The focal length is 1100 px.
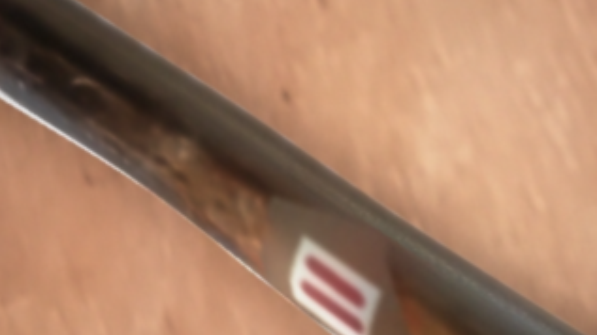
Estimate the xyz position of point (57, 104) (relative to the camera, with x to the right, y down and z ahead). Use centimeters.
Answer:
(-5.6, -1.5, 26.2)

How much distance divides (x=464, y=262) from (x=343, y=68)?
55 millimetres

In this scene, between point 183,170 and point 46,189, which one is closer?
point 183,170

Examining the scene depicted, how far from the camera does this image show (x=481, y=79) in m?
0.234

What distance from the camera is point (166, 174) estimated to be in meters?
0.247

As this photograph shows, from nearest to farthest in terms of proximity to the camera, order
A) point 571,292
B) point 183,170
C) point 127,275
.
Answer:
point 571,292 < point 183,170 < point 127,275

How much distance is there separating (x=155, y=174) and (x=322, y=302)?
5.0cm

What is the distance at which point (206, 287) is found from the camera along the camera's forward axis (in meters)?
0.266

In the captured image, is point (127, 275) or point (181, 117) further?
point (127, 275)

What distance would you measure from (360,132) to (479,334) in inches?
2.28

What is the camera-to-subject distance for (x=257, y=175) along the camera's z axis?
236mm

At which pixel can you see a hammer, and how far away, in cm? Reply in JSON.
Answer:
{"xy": [40, 68], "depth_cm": 26.4}

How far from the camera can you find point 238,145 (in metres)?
0.240

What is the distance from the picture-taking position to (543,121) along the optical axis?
0.227 m

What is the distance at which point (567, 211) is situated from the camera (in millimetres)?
224

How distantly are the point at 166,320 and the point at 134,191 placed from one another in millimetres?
33

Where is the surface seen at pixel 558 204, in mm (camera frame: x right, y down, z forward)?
(54, 8, 225)

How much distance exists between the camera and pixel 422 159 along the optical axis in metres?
0.240
